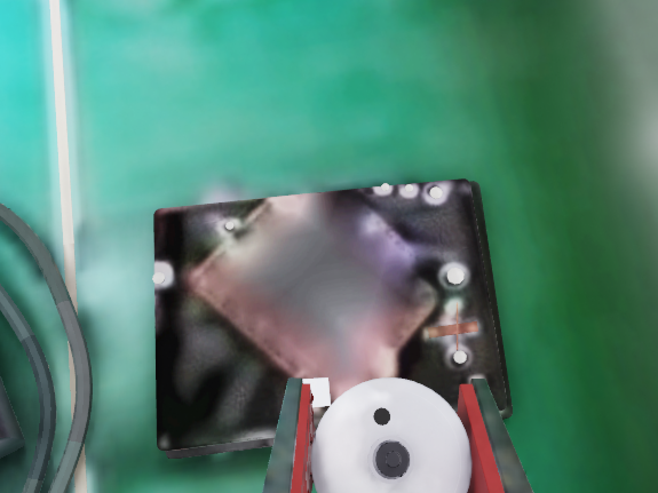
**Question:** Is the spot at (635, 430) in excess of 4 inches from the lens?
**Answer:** Yep

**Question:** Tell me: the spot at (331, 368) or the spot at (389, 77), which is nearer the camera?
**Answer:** The spot at (331, 368)

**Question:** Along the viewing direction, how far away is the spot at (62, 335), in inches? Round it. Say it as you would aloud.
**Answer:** Eleven inches

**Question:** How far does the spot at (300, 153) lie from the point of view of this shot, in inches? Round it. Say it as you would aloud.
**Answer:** Twelve inches

